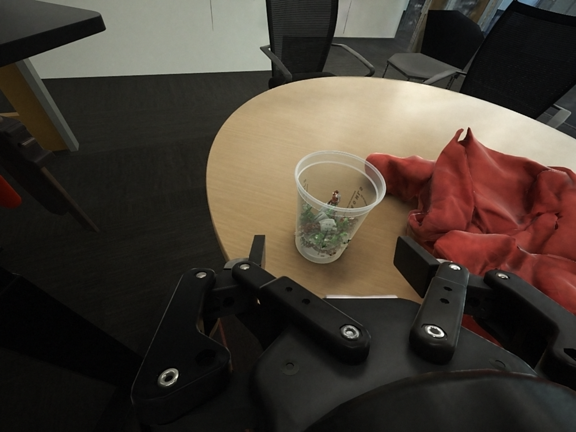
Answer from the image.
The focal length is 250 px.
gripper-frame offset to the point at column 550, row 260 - Right 242 mm, down 53 mm, forward 55 mm.
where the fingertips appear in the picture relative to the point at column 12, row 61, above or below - Below.
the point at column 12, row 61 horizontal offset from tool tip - Left 280 mm.
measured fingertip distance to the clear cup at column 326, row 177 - 141 mm.
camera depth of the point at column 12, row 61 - 227 mm.
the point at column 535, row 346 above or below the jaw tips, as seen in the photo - Below.
